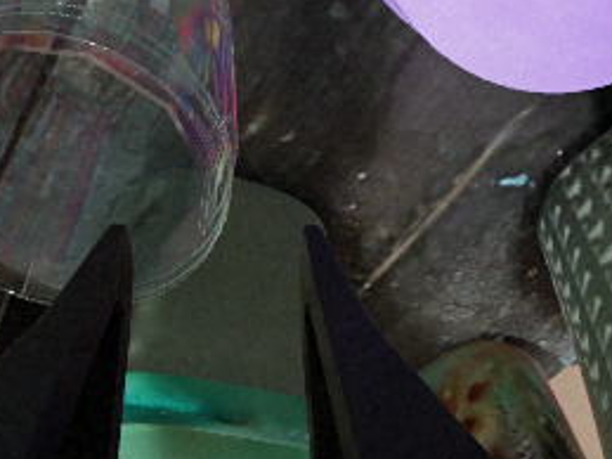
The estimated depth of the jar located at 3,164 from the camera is 19.7 cm.
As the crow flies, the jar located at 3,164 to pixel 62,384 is 13.9 cm.
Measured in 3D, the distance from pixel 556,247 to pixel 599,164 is 4.3 cm.
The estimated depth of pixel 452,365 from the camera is 36.9 cm.
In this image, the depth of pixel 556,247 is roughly 28.2 cm.
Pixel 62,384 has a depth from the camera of 8.5 cm.
